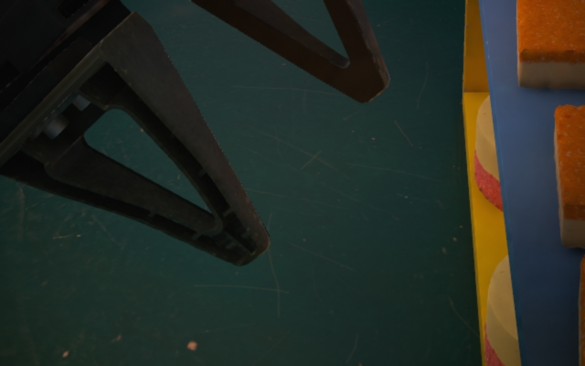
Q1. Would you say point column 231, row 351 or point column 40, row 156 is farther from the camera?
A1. point column 231, row 351

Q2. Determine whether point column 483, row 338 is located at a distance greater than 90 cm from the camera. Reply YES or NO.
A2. NO

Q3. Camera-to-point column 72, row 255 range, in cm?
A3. approximately 71.4 cm

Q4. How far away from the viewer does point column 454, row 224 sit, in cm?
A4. approximately 72.1 cm

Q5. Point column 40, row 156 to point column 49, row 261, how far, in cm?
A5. approximately 36.6 cm

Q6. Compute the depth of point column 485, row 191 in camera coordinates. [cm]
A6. approximately 71.1 cm

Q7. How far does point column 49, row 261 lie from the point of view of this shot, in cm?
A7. approximately 71.0 cm

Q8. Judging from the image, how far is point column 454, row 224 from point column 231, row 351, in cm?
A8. approximately 15.6 cm

